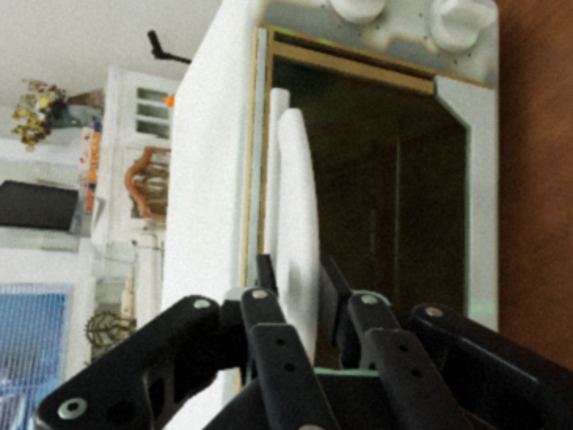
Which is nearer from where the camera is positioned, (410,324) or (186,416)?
(410,324)

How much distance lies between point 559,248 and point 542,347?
0.063 m

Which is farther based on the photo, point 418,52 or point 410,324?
point 418,52

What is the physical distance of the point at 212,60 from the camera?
10.48 inches

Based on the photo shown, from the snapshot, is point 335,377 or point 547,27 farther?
point 547,27

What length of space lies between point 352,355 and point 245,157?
10.7 centimetres

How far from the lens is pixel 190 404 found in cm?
24.6

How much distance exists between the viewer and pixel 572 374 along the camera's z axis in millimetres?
103

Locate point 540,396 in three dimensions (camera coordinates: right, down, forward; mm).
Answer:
(57, 43, 99)

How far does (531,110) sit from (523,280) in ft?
0.375

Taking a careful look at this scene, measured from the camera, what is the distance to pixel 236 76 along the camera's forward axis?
216 millimetres

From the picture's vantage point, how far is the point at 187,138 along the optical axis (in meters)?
0.323

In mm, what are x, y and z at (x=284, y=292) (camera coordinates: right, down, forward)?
(-4, 36, 172)

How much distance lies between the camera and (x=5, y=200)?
5.264 ft

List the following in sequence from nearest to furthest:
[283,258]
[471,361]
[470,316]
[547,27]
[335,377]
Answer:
1. [335,377]
2. [471,361]
3. [283,258]
4. [470,316]
5. [547,27]

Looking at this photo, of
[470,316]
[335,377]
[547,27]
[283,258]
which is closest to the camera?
[335,377]

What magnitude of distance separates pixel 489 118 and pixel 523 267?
102 mm

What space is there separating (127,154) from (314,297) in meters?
1.871

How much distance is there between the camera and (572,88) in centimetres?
26.6

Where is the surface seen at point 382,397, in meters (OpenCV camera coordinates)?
(0.019, 0.041, 0.088)

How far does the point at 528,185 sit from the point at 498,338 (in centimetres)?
20.2

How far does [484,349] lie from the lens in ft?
0.359

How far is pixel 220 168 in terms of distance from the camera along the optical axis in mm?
228
